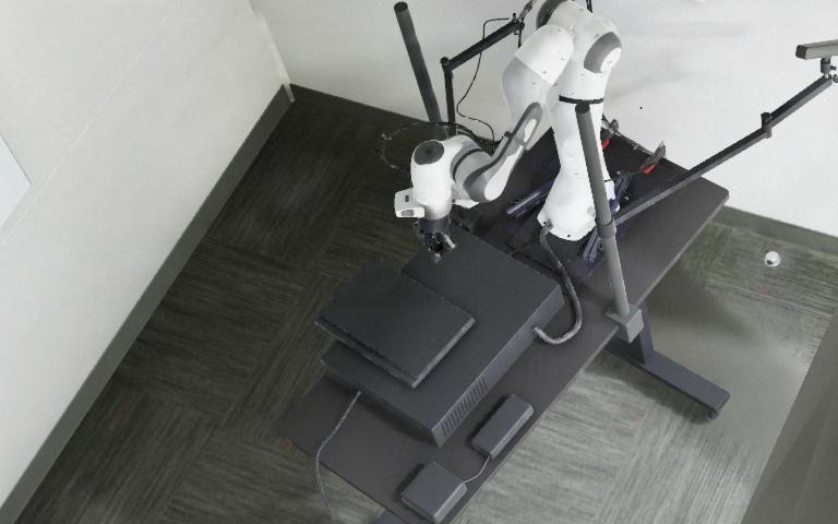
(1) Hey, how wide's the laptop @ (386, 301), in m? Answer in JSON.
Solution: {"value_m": 0.24}
